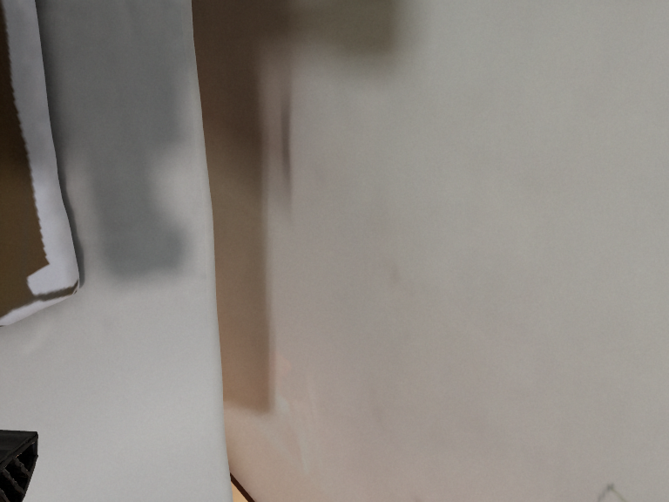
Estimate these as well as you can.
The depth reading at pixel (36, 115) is 29.2 centimeters.
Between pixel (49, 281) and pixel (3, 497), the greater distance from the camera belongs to pixel (49, 281).
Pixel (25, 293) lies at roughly 31.6 centimeters from the camera.
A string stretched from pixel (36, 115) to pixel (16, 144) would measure 1.3 centimeters.
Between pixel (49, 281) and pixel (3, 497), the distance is 17.8 centimeters.
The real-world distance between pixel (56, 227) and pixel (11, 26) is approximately 8.1 centimeters.
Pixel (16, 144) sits 29.1 centimeters from the camera.
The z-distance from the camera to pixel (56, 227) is 31.3 centimeters.
